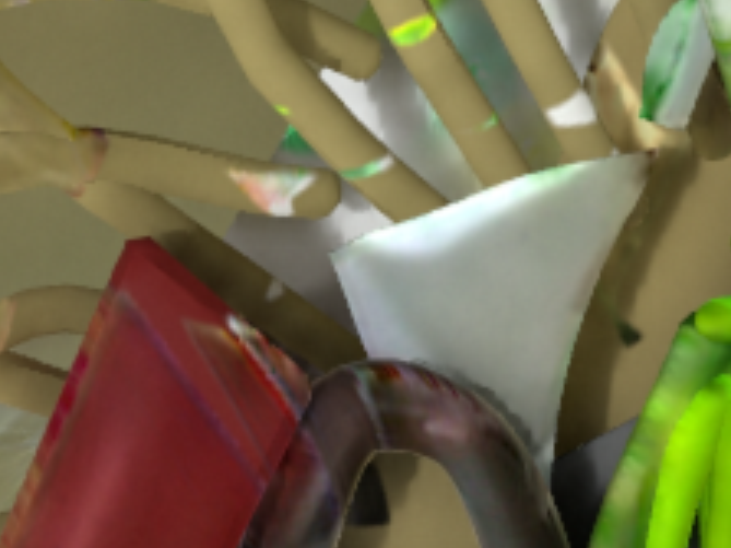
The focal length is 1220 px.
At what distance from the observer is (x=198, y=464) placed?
0.161m

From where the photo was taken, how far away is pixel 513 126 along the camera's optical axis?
0.617ft

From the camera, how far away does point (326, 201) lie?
180mm

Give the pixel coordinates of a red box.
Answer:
(77, 546)

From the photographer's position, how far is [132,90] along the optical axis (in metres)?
0.625

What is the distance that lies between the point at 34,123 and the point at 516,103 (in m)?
0.067

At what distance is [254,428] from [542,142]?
0.063 metres

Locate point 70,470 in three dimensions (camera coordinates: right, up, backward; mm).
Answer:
(-36, -25, -162)

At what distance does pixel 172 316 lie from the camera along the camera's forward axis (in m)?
0.160

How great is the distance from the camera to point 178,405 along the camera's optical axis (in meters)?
0.161

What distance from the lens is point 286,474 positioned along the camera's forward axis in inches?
6.51

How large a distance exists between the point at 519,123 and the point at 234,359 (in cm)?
5.9

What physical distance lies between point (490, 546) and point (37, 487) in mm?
57

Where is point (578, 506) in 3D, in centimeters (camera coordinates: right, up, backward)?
(3.1, -3.4, -17.5)

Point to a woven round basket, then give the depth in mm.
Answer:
(631,231), 178 mm

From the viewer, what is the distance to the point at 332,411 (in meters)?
0.161
